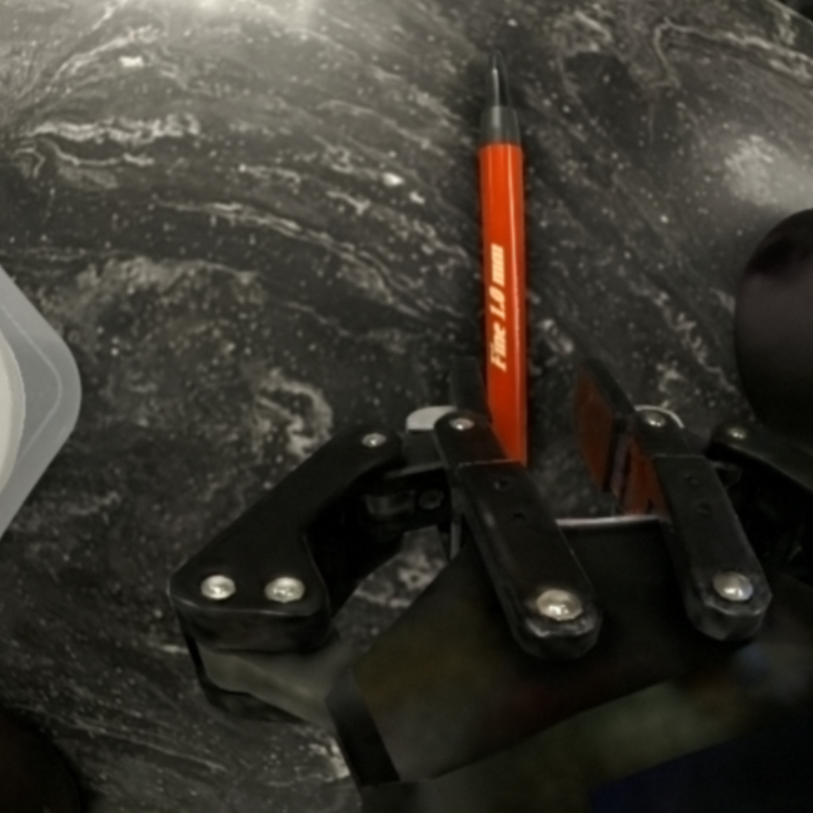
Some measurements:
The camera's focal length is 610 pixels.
left shift needed to align gripper with point [272, 371]?
Yes
how far is the hand from the orange-red pen @ [508, 328] at the finger tips
22 millimeters
Fingertips to point [61, 85], what's the distance?
204 millimeters
How far is point [272, 371] beyond where the jaws currently end, along the gripper axis?
26 millimeters
